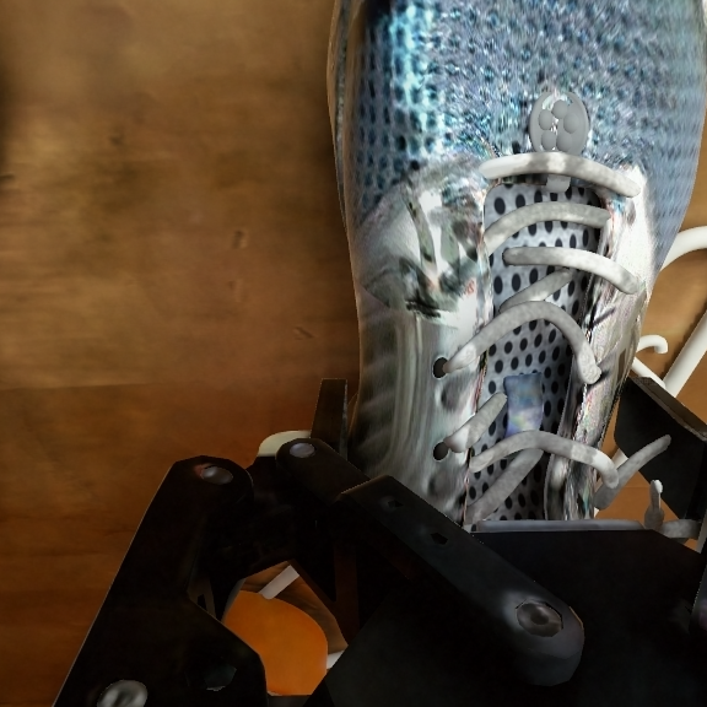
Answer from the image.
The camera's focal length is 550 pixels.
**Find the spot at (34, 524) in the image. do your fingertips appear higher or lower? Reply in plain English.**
In the image, the fingertips appear higher than the spot at (34, 524).

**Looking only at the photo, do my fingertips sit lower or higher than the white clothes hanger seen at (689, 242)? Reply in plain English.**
In the photo, the fingertips appear lower than the white clothes hanger seen at (689, 242).

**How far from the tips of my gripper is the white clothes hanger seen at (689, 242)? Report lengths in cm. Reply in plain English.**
Distance from the fingertips to the white clothes hanger seen at (689, 242): 9.6 cm.

